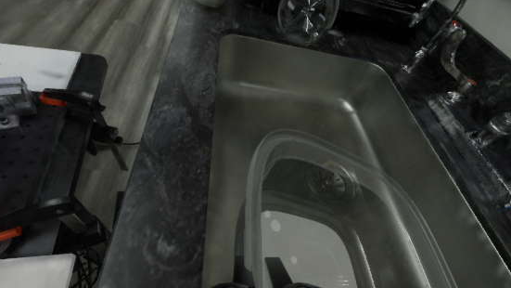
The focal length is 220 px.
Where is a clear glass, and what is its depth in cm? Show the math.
Location: (300, 22)
Endpoints: (280, 0), (335, 19)
Size in the image = √((335 - 280)² + (19 - 0)²) = 58 px
Physical size ≈ 11.7 cm
Distance from the camera = focal length × physical size / size in the image = 220 × 11.7 / 58 = 44.4 cm
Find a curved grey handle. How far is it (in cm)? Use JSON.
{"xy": [458, 33], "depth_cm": 41.4}
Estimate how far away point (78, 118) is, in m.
0.42
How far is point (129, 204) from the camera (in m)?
0.23
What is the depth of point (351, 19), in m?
0.55
